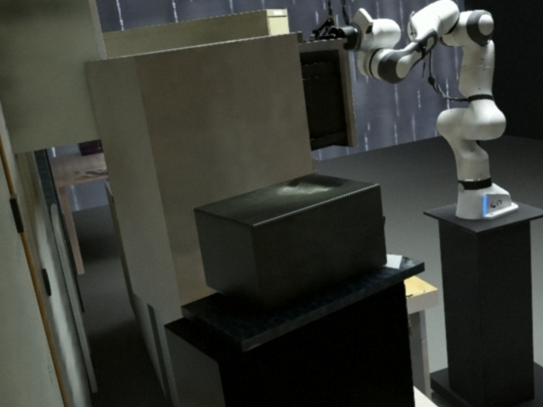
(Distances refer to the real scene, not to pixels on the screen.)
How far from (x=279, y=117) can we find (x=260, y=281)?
67.4cm

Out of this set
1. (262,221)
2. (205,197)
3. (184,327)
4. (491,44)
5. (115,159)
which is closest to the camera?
(262,221)

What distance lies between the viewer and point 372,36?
196.4 cm

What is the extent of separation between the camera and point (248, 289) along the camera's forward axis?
43.93 inches

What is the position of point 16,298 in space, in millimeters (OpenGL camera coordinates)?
(-382, -143, -959)

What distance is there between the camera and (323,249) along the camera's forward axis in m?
1.146

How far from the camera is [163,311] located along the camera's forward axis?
1.713 metres

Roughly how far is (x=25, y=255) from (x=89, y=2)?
797mm

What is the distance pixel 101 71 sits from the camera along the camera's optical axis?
1.637 m

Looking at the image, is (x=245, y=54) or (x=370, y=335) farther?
(x=245, y=54)

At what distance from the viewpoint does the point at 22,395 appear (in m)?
0.791

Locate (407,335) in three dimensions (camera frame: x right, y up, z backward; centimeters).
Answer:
(26.5, -25.8, -124.7)

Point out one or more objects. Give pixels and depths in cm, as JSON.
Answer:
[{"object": "black machine", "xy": [245, 382], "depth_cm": 103.9}]

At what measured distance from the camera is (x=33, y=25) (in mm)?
1698

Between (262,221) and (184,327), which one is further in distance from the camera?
(184,327)

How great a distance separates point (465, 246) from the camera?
7.591ft

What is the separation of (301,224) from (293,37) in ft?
2.302

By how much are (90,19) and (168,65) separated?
0.413 m
